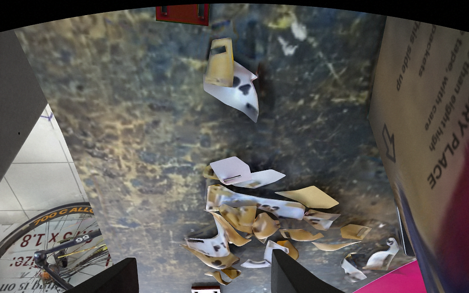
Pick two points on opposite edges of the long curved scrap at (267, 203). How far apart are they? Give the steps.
Real span ≈ 7.7 cm
Opposite edges: (207, 197), (305, 207)
Apparent span = sqrt((305 - 207)^2 + (207 - 197)^2) = 99 px
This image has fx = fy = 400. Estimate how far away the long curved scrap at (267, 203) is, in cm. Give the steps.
Depth = focal length * real span / apparent span = 400 * 7.7 / 99 = 31.1 cm
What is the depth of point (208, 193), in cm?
30.2
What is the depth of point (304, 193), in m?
0.306
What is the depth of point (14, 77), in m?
0.566
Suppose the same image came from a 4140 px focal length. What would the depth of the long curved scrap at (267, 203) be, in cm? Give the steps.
Depth = focal length * real span / apparent span = 4140 * 7.7 / 99 = 322.0 cm
